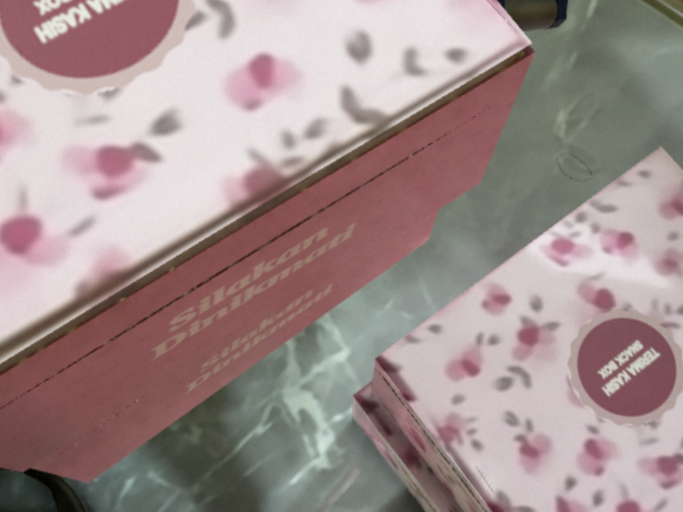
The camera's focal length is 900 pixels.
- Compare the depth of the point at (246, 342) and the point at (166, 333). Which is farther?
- The point at (246, 342)
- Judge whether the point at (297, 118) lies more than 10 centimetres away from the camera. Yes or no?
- Yes
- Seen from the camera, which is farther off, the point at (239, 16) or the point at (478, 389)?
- The point at (478, 389)
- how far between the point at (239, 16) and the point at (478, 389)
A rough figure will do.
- 18 centimetres
